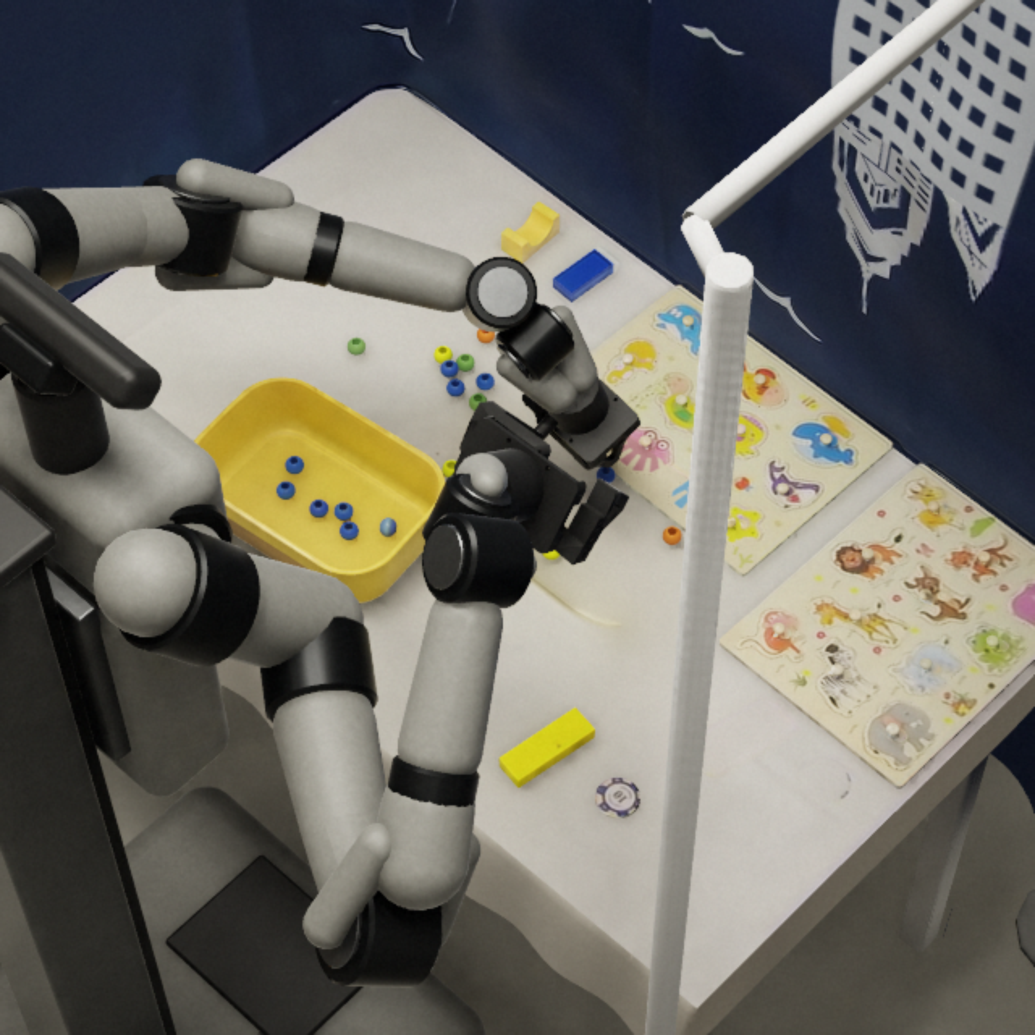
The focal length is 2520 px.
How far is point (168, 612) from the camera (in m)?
1.816
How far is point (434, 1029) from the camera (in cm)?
273.3
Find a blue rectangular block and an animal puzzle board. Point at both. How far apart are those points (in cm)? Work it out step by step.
Blue rectangular block: at (582, 274), depth ≈ 262.4 cm
Animal puzzle board: at (990, 595), depth ≈ 239.7 cm
Offset across the image ≈ 50.4 cm
Depth offset = 262.4 - 239.7 = 22.7 cm
Total distance = √(offset across the image² + depth offset²) = √(50.4² + 22.7²) = 55.3 cm
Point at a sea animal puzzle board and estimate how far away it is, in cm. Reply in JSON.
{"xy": [799, 400], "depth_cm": 253.6}
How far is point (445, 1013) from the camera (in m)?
2.745
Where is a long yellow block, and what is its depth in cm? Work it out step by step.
Pixel: (550, 751)
Edges: (506, 774), (586, 721)
Span in the image = √((586 - 506)² + (774 - 721)²) = 96 px
Real span ≈ 9.0 cm
Distance from the camera = focal length × real span / span in the image = 2520 × 9.0 / 96 = 236.2 cm
